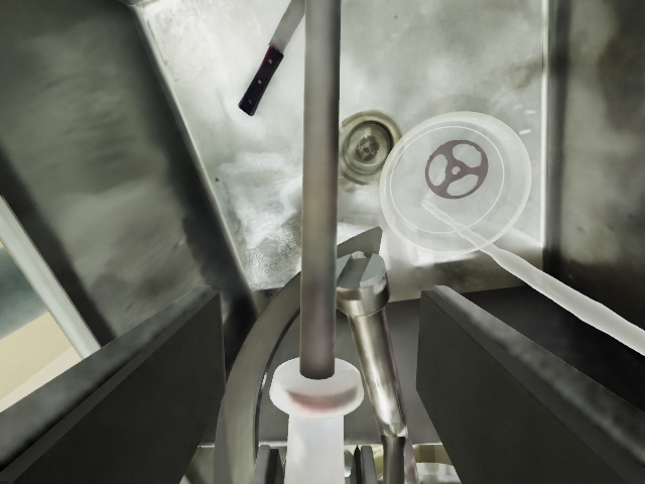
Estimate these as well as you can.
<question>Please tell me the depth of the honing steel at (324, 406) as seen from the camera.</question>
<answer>around 0.082 m</answer>
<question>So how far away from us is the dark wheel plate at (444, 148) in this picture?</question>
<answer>around 0.477 m</answer>
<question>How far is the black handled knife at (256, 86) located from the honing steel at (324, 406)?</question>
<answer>around 0.511 m</answer>
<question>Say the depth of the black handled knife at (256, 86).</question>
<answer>around 0.478 m</answer>
